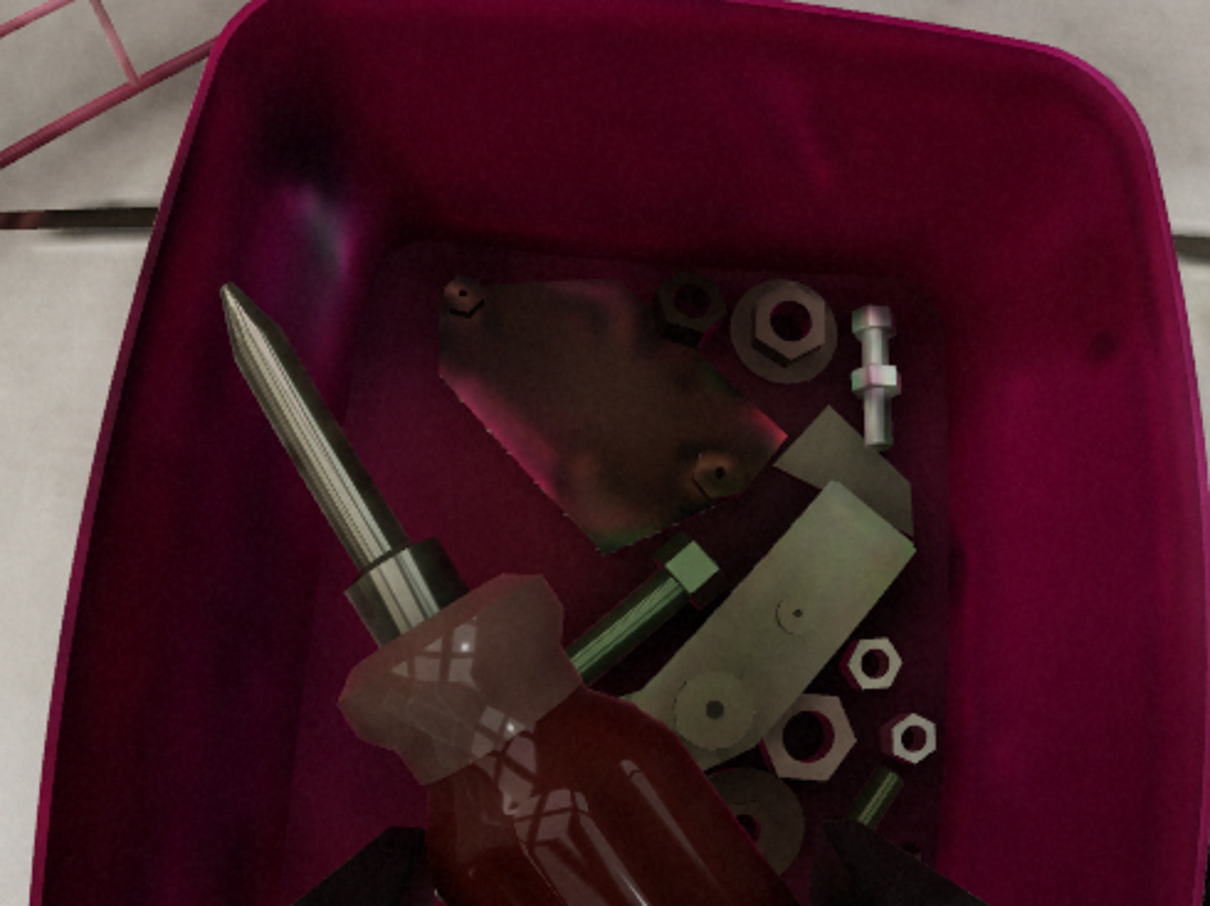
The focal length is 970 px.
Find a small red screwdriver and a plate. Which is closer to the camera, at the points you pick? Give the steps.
Small red screwdriver: at (546, 865), depth ≈ 7.4 cm
Plate: at (571, 401), depth ≈ 17.7 cm
Depths: 7.4 < 17.7
Closer to the camera: small red screwdriver
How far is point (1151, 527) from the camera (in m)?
0.116
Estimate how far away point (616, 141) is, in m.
0.162
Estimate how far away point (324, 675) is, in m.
0.159
